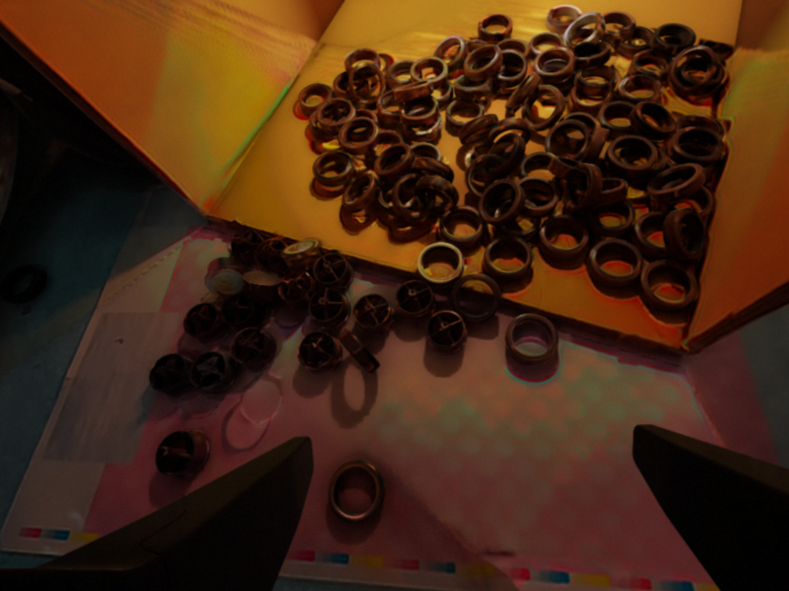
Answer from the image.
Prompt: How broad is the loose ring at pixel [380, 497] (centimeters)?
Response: About 3.3 centimeters across.

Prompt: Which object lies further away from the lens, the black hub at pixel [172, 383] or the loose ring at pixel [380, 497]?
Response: The black hub is deeper.

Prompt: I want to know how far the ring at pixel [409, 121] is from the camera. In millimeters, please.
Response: Somewhere near 307 millimeters.

